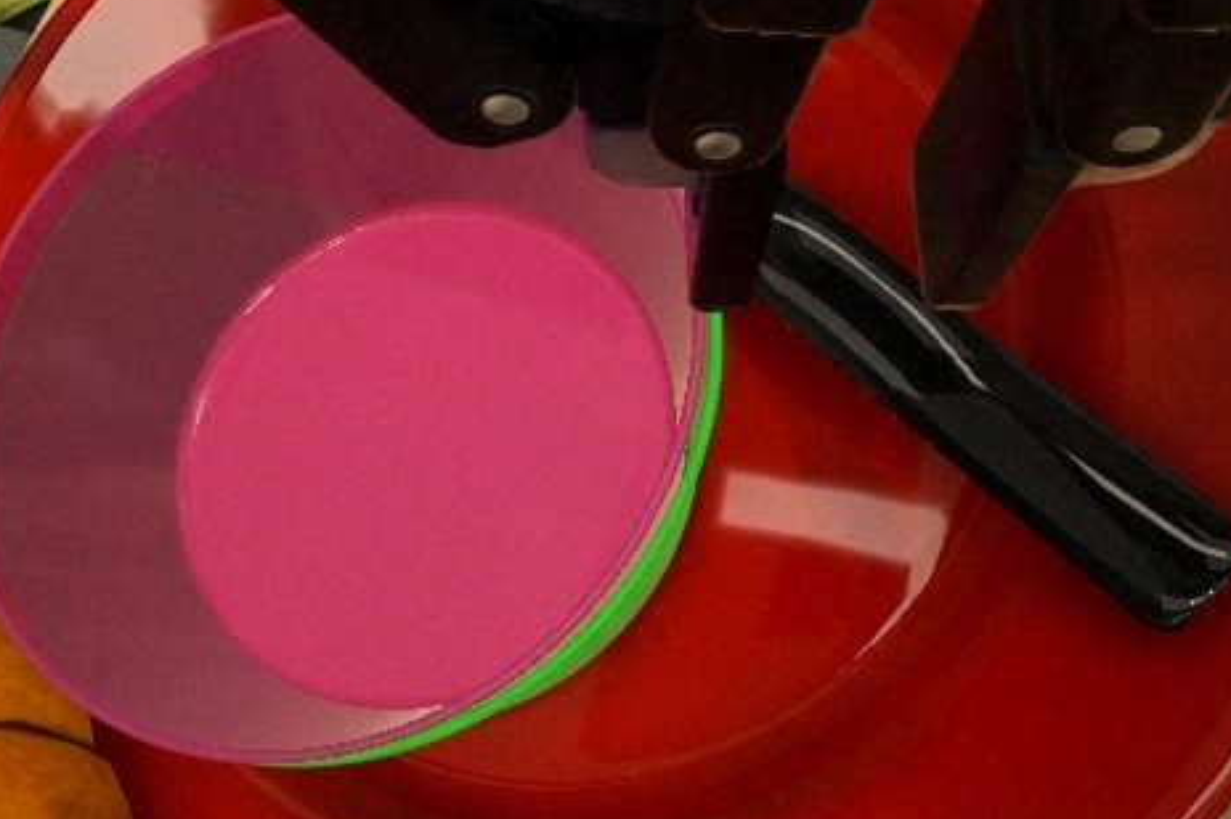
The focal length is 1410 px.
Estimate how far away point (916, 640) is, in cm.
22.5
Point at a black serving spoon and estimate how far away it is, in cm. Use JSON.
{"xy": [1155, 512], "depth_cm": 20.0}
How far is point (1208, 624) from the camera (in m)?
0.198
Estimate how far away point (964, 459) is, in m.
0.213
